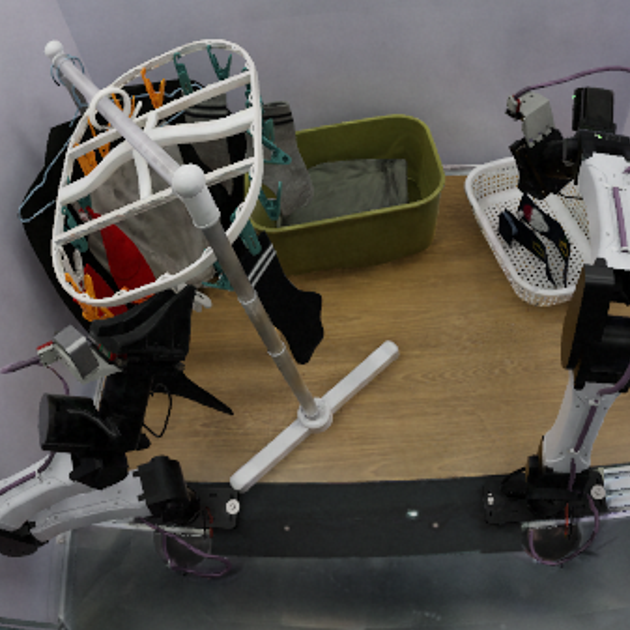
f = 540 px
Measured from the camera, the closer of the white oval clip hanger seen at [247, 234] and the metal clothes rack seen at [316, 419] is the white oval clip hanger.
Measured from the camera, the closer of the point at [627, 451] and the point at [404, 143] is the point at [627, 451].
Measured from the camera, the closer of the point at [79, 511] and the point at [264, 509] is the point at [79, 511].
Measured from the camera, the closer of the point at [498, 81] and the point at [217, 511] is the point at [217, 511].
